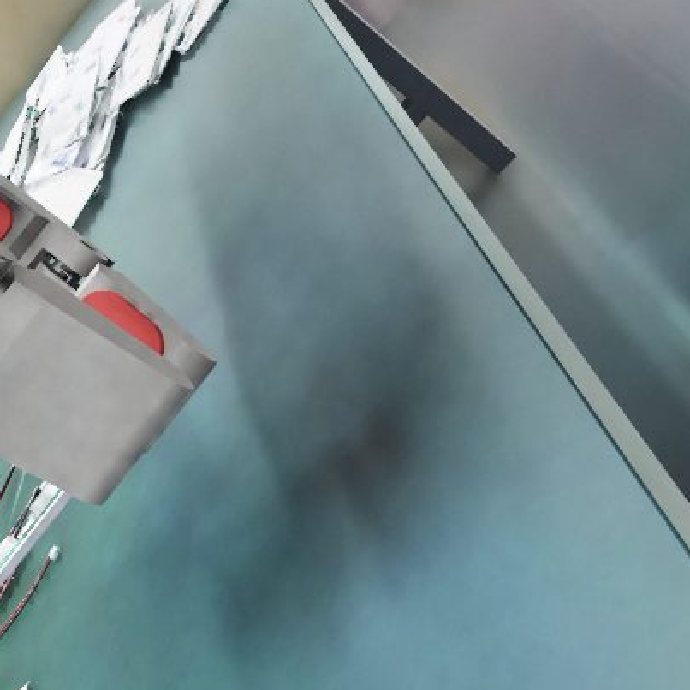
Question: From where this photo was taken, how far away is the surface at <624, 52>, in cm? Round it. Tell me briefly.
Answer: 144 cm, roughly.

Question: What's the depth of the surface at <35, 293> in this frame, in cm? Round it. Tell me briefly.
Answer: Close to 21 cm.

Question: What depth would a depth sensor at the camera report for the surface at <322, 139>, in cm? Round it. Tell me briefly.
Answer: That's 42 cm.

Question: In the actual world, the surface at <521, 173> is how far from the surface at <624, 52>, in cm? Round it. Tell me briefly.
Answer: Best guess: 23 cm.

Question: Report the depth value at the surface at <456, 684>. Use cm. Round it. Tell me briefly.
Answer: 25 cm or so.

